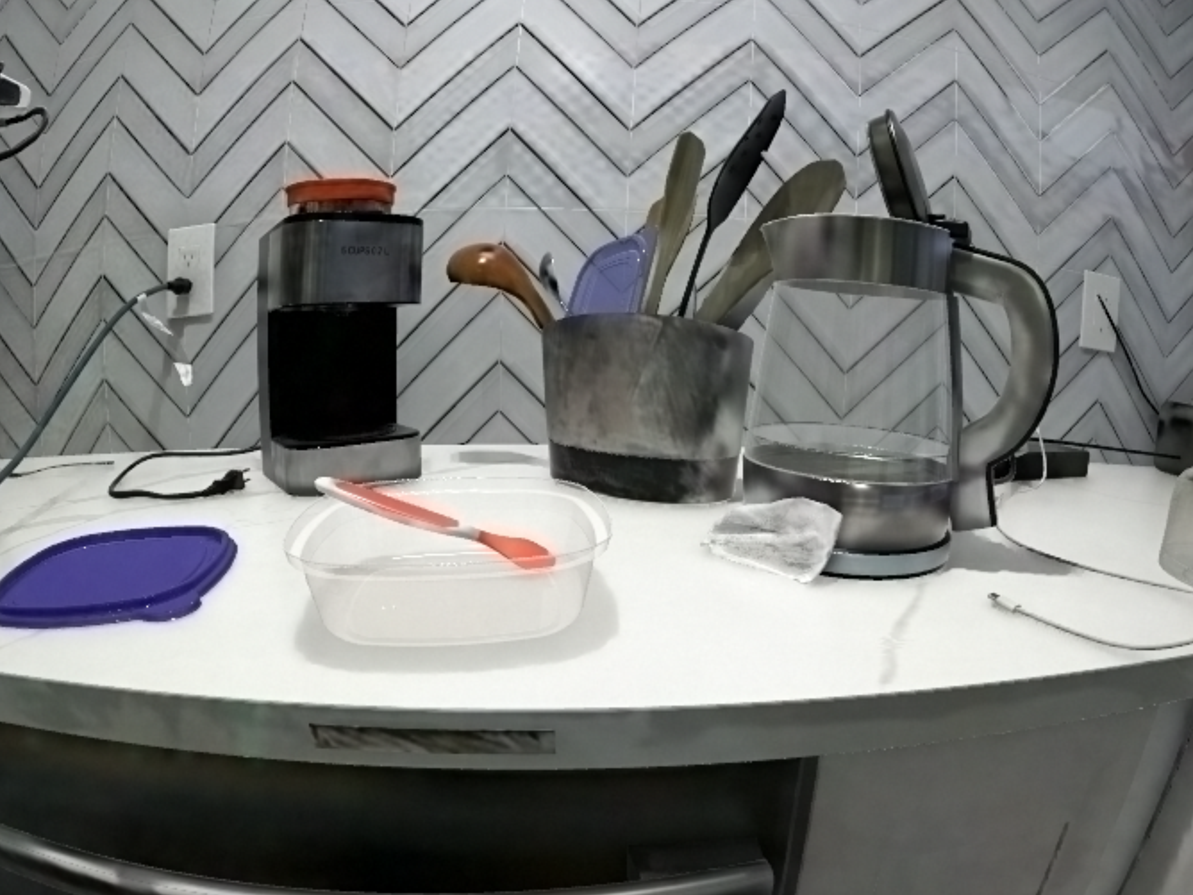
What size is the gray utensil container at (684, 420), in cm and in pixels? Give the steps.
True size ≈ 16.0 cm
Edges: (628, 501), (650, 313)
Apparent size = √((650 − 628)² + (501 − 313)²) = 189 px
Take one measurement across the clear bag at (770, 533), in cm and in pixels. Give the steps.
True size ≈ 4.7 cm
Edges: (759, 569), (781, 500)
Apparent size = √((781 − 759)² + (569 − 500)²) = 72 px
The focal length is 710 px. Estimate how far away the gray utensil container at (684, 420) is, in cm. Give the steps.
Depth = focal length × true size ÷ apparent size = 710 × 16.0 ÷ 189 = 60.1 cm
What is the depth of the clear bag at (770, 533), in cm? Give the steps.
Depth = focal length × true size ÷ apparent size = 710 × 4.7 ÷ 72 = 46.3 cm
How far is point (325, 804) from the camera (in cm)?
29.0
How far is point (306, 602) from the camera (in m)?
0.35
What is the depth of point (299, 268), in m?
0.51
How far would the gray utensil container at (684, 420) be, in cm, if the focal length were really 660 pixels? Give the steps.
Depth = focal length × true size ÷ apparent size = 660 × 16.0 ÷ 189 = 55.9 cm
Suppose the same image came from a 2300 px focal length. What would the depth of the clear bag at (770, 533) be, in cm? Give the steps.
Depth = focal length × true size ÷ apparent size = 2300 × 4.7 ÷ 72 = 150.1 cm
